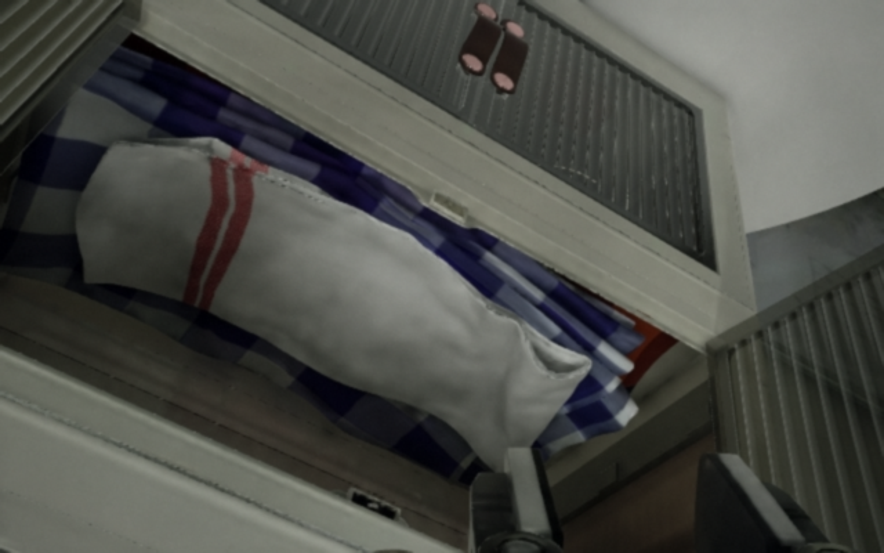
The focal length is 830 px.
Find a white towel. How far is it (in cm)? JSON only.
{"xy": [220, 209], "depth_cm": 50.9}
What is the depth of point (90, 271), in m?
0.539
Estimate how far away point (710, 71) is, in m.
0.724
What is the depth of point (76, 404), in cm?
28.1
